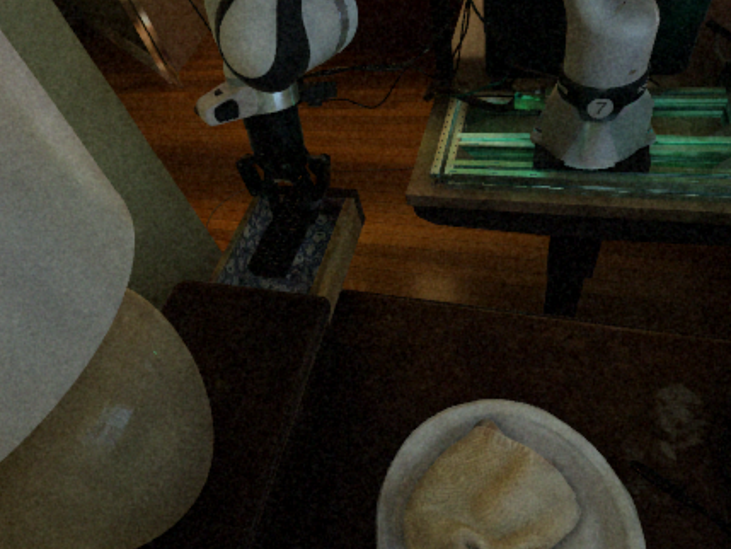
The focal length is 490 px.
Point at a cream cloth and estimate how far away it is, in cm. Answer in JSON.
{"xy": [512, 515], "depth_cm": 48.7}
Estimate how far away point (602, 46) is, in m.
0.64
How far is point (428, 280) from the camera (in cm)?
177.1
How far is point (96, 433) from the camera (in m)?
0.32
